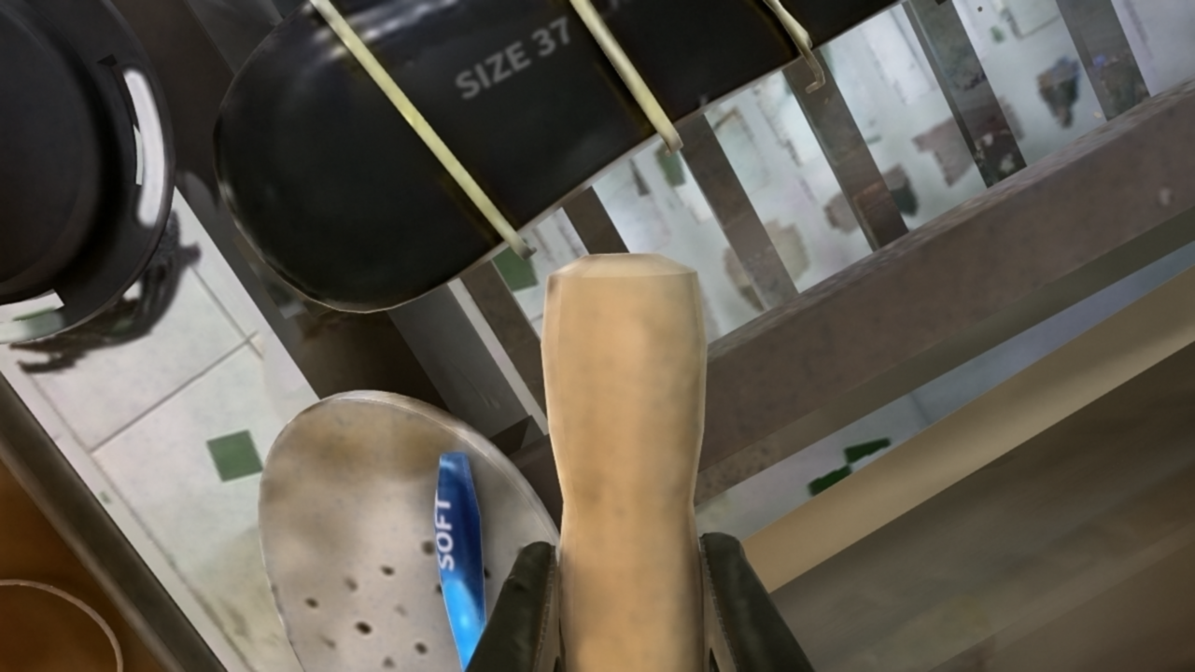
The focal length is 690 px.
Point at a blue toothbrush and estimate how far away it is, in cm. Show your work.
Position in the image: (457, 567)
Edge pixels: (437, 563), (482, 560)
Size in the image = sqrt((482 - 437)^2 + (563 - 560)^2) = 45 px
Actual size: about 1.1 cm
Distance from the camera = focal length * actual size / size in the image = 690 * 1.1 / 45 = 16.9 cm
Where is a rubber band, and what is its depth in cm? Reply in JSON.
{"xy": [30, 583], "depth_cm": 18.4}
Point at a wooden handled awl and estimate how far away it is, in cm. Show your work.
Position in the image: (631, 484)
Edge pixels: (555, 462), (699, 462)
Size in the image = 699 - 555 = 144 px
Actual size: about 1.9 cm
Distance from the camera = focal length * actual size / size in the image = 690 * 1.9 / 144 = 9.1 cm
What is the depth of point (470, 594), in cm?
16.6
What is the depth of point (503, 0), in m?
0.123
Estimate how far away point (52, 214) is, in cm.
15.6
